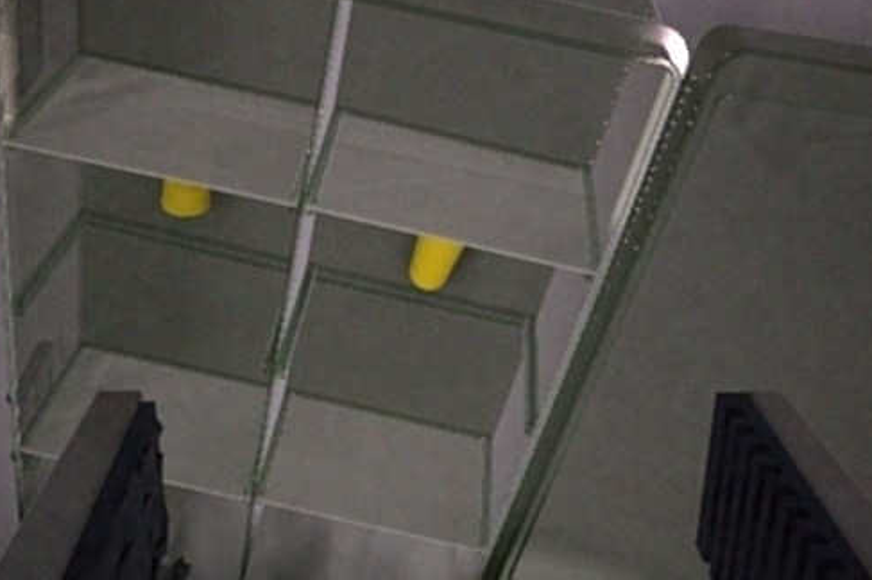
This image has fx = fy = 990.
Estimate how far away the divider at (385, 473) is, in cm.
27.3
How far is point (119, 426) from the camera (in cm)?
12.0
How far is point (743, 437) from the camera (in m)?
0.118
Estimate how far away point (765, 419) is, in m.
0.122
